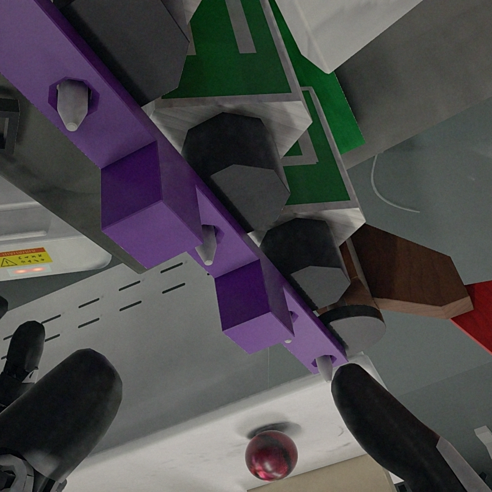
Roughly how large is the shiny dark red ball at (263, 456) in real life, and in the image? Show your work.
Physical size ≈ 7.1 cm
Opposite edges: (245, 456), (297, 456)
Size in the image = 297 - 245 = 52 px
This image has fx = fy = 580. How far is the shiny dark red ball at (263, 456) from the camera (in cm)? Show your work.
Distance from the camera = focal length · physical size / size in the image = 580 · 7.1 / 52 = 79.2 cm
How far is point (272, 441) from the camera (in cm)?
76.4
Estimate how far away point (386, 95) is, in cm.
31.4
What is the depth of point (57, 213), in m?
0.34
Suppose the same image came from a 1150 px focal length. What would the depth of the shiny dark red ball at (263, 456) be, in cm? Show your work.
Distance from the camera = focal length · physical size / size in the image = 1150 · 7.1 / 52 = 157.0 cm
